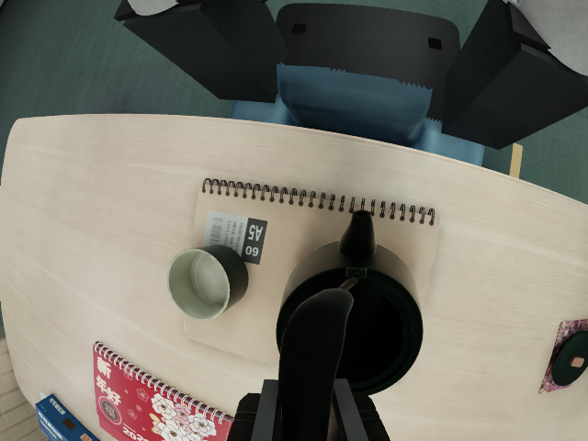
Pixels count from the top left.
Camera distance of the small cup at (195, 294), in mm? The camera is 230 mm from the small cup at (195, 294).
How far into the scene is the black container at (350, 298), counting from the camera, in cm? That's 9.2 cm.
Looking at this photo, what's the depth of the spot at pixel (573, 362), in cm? The depth is 15.9 cm.
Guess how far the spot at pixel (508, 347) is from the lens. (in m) I'd say 0.194 m.
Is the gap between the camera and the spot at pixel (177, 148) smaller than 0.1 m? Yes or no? no
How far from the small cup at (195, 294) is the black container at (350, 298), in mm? The distance is about 177 mm.
